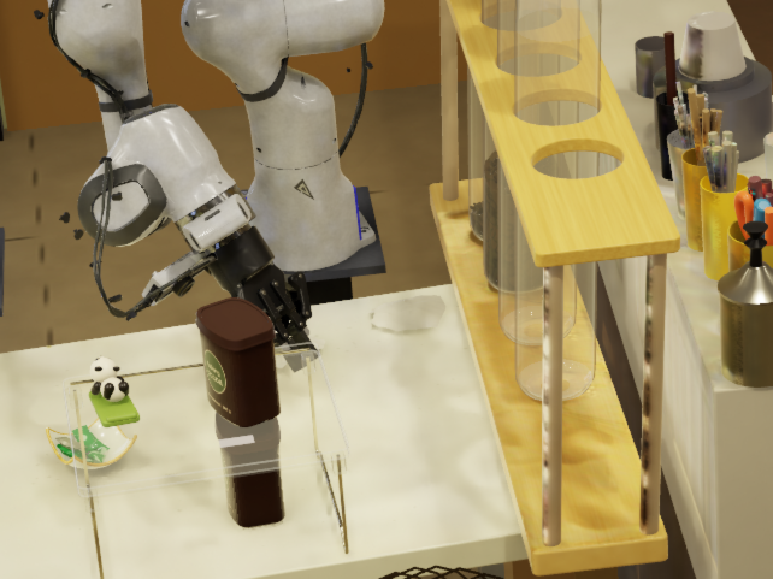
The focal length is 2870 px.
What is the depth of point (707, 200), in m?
3.115
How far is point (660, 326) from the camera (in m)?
2.951
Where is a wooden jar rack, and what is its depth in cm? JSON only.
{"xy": [565, 497], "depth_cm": 316.0}
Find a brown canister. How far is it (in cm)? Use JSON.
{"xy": [243, 403], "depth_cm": 313.9}
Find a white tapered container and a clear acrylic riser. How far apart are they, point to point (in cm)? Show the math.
White tapered container: at (710, 47), depth: about 337.7 cm
Clear acrylic riser: at (167, 459), depth: about 311.0 cm
Offset in the image plane: about 77.8 cm
Depth offset = 337.7 - 311.0 = 26.7 cm
Distance = sqrt(offset in the image plane^2 + depth offset^2) = sqrt(77.8^2 + 26.7^2) = 82.3 cm
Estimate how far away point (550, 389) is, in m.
2.976
